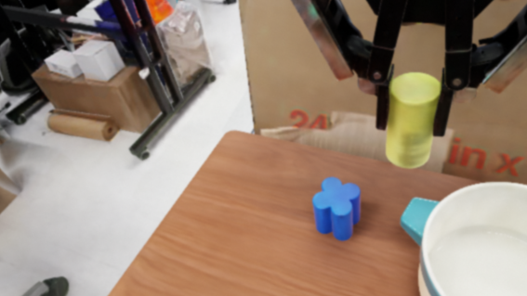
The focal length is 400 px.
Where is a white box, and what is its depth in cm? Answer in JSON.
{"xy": [98, 54], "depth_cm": 145.0}
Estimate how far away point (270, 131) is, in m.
0.49
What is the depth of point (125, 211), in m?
1.38
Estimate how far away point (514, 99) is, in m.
0.35
